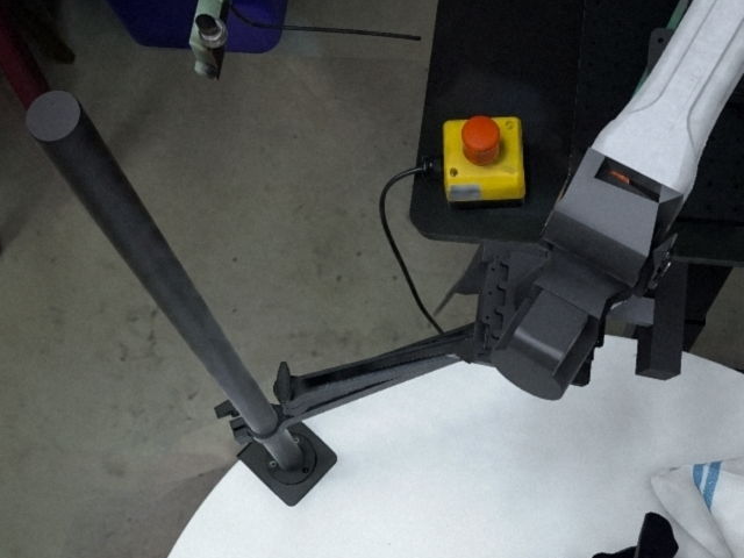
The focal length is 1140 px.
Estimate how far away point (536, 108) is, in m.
1.207
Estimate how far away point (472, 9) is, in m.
1.257
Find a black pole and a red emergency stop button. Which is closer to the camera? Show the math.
Black pole: at (94, 177), depth ≈ 55.0 cm
Red emergency stop button: at (485, 133), depth ≈ 109.3 cm
Depths: 55.0 < 109.3
Closer to the camera: black pole
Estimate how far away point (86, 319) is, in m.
2.095
